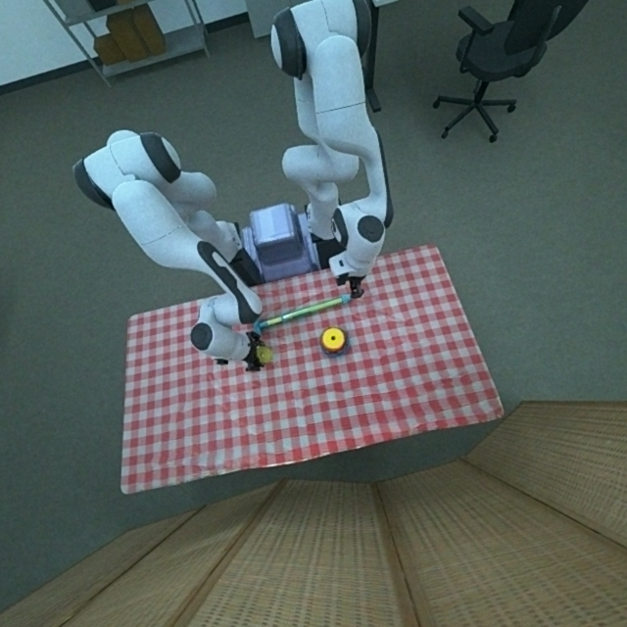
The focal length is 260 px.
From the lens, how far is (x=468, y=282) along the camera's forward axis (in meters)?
1.77

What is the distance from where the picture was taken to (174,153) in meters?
0.59

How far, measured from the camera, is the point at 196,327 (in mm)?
680

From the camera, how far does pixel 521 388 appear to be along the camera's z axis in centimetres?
153.5

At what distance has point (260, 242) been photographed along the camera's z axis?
3.954 ft

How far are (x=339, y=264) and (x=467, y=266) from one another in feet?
4.72

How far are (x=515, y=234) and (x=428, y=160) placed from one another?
0.90 metres

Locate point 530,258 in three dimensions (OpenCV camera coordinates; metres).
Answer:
(1.469, -0.375, 1.772)

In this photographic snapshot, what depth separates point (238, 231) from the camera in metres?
1.25

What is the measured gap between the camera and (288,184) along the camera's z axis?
2237mm

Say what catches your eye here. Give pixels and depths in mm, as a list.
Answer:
- toy pump (257, 328): 1075 mm

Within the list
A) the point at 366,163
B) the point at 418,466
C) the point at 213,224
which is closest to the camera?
the point at 366,163

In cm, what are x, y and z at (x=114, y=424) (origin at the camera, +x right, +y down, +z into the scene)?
(-135.0, 75.3, 177.3)

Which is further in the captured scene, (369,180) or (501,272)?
(501,272)

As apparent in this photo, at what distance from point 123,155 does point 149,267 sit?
1.86 metres

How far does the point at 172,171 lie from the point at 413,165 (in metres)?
2.11

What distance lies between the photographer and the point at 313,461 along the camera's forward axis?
5.092 ft
